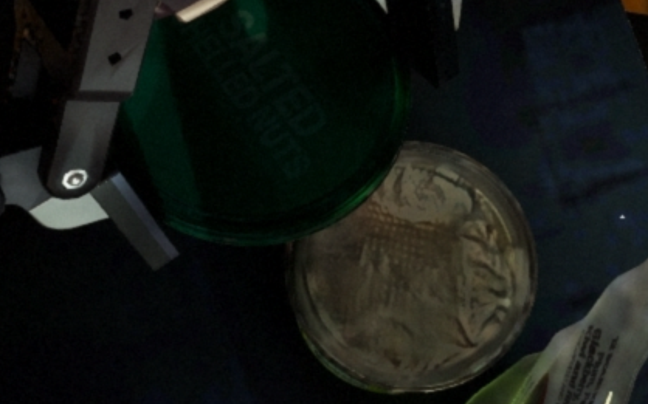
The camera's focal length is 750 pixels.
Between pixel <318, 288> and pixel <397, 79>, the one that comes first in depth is pixel <397, 79>.
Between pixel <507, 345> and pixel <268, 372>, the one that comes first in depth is pixel <507, 345>.
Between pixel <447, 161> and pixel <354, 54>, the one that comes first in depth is pixel <354, 54>.
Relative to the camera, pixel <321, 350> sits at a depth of 24.2 centimeters.
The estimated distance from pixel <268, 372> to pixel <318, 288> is 6.6 centimeters.
